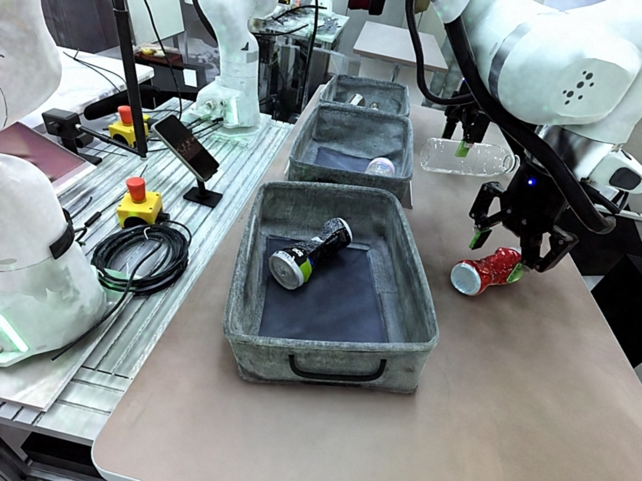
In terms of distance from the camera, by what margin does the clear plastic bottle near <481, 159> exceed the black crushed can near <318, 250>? 32.1cm.
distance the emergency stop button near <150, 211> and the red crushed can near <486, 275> 62.6cm.
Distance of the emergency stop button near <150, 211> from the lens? 73.1cm.
